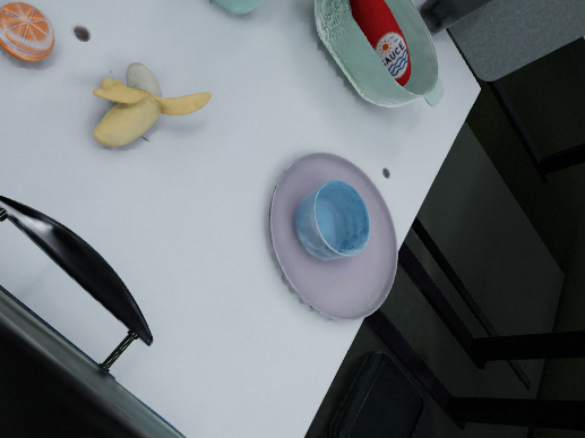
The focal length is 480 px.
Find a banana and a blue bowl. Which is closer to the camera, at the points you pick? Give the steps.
Banana: at (125, 122), depth: about 54.3 cm
Blue bowl: at (342, 232), depth: about 77.3 cm
Comparison: 54.3 < 77.3
Answer: banana
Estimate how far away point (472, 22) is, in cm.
106.8
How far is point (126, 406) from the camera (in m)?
0.336
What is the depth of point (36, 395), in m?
0.299
